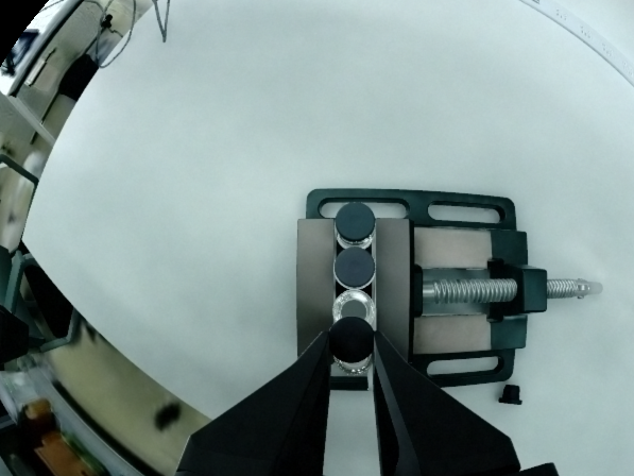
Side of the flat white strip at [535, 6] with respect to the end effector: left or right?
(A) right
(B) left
A
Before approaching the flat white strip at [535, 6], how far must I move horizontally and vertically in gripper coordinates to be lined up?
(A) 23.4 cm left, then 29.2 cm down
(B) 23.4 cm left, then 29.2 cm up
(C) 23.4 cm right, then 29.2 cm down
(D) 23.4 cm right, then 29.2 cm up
D
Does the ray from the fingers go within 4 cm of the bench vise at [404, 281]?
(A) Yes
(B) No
A
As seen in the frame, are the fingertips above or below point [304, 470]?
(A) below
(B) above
B
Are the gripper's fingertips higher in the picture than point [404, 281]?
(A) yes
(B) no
B
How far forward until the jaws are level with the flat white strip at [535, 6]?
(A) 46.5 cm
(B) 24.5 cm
B
